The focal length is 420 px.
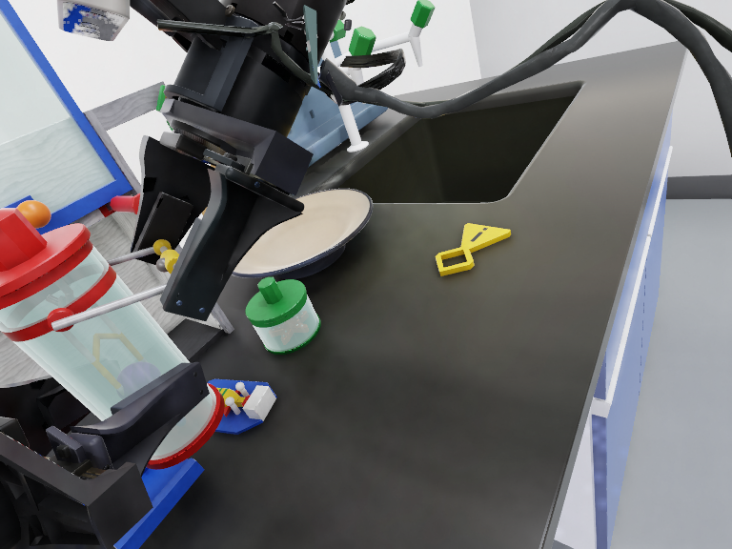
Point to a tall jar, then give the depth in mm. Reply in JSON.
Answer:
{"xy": [71, 299], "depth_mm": 189}

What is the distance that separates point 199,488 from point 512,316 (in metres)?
0.304

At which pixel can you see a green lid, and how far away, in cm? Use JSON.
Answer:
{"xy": [262, 303], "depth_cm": 44.7}

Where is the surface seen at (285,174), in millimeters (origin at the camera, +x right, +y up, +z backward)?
(-32, 40, -169)

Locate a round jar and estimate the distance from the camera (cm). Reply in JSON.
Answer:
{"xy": [301, 322], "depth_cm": 43.6}

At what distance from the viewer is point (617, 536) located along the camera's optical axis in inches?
33.56

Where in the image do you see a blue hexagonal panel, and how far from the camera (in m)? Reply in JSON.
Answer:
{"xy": [257, 396], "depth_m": 0.378}

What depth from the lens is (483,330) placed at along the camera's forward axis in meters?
0.384

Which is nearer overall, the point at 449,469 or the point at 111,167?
the point at 449,469

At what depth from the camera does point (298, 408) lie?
1.238 feet

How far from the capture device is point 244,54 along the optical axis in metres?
0.194

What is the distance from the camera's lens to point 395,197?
41.66 inches

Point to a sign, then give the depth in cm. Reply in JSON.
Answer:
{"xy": [474, 241], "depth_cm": 49.5}

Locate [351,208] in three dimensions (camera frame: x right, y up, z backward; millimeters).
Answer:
(-21, 95, -605)

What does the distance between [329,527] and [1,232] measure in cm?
25.1

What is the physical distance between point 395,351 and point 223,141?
25.8 cm

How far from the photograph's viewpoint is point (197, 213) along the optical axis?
27.6 centimetres

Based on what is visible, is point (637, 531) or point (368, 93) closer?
point (368, 93)

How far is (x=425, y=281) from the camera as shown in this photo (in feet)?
1.552

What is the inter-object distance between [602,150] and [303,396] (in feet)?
1.744

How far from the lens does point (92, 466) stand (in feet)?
0.544

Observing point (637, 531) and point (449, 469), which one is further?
point (637, 531)
